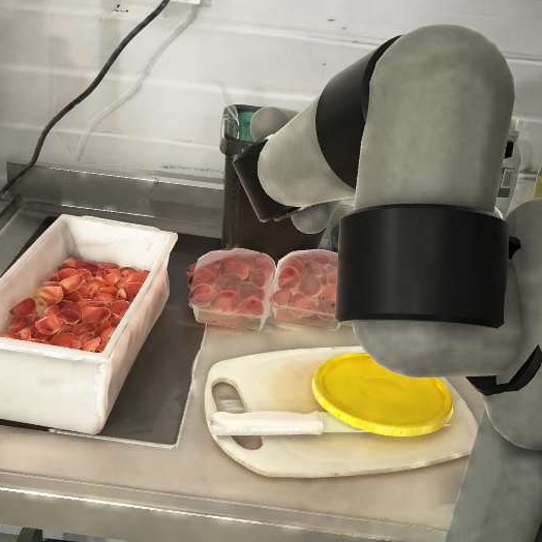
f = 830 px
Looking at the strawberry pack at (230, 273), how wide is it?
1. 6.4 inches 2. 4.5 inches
2
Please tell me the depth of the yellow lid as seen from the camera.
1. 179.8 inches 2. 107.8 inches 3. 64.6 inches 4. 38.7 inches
4
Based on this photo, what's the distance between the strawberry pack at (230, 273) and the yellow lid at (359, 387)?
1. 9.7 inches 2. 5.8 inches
1
